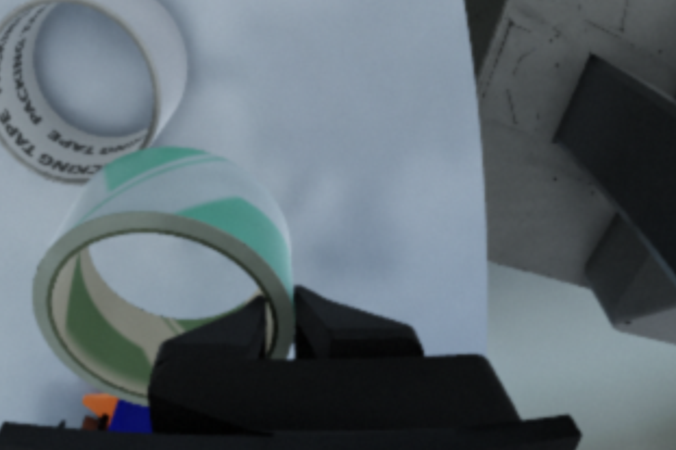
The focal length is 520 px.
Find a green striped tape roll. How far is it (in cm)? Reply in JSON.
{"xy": [172, 192], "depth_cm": 15.5}
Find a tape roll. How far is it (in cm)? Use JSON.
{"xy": [29, 133], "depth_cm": 22.0}
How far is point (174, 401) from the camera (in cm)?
9.2
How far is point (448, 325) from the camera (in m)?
0.31
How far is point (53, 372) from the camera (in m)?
0.36
